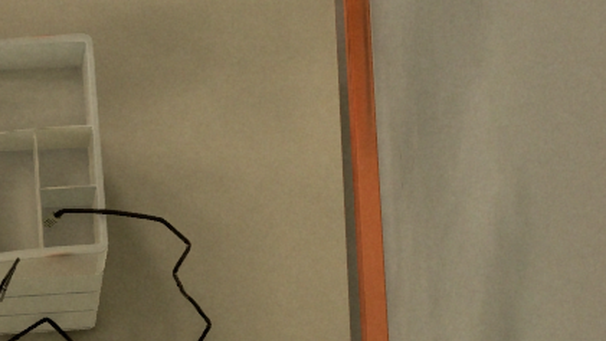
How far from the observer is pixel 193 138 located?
2336 millimetres

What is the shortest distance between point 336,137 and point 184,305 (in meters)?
0.268

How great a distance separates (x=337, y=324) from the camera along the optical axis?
7.489 feet

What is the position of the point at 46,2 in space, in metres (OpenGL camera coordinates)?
(-0.292, 0.192, -2.370)

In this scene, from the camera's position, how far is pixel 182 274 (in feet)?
7.476

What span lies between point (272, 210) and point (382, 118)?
16.3 centimetres

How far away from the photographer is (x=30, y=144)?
2071mm

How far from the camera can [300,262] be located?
230.2cm

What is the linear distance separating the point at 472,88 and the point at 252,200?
0.497 metres

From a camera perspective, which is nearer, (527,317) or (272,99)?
(527,317)

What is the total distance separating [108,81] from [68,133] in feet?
0.990

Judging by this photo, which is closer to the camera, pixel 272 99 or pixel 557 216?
pixel 557 216

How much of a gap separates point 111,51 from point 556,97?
2.863 feet

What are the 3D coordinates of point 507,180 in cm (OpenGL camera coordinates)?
(17.4, -0.9, -175.0)

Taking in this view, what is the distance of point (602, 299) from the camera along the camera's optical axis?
1.466m

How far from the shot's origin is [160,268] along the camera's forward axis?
2278mm

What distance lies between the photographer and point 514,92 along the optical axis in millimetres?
1728

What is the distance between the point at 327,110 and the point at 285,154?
0.246 feet

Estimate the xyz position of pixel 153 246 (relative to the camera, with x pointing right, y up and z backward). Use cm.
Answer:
(-16.5, -8.4, -228.5)

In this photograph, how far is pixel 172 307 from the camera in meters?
2.264
